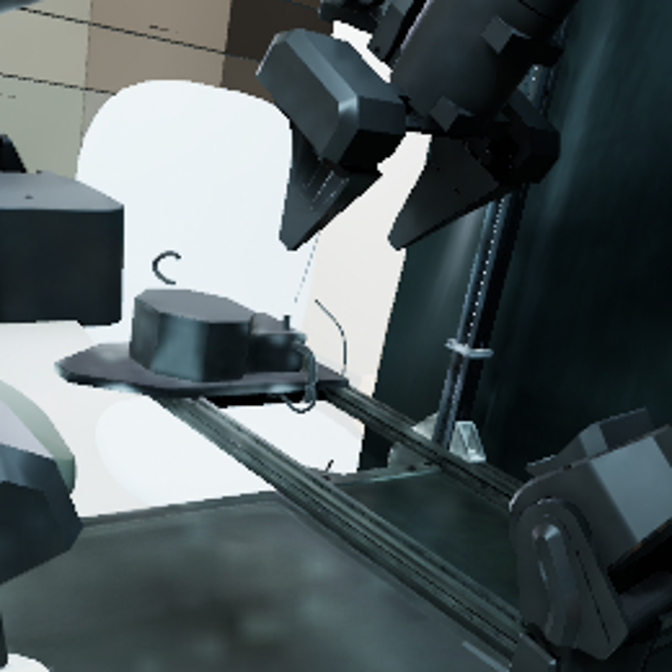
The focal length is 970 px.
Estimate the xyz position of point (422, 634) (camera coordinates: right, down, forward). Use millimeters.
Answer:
(52, 177, 554)

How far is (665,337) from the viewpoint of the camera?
69.1cm

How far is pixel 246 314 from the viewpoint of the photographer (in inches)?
34.26

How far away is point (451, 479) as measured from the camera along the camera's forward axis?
0.808 metres

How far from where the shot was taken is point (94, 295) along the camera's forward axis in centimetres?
26.8

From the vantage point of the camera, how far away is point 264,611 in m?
0.548

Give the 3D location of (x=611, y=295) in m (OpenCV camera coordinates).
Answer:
(0.202, -0.026, 0.719)

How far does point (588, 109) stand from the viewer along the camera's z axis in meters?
0.740

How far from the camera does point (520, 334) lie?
2.607 ft

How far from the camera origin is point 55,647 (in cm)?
47.9

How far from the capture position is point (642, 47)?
0.700m
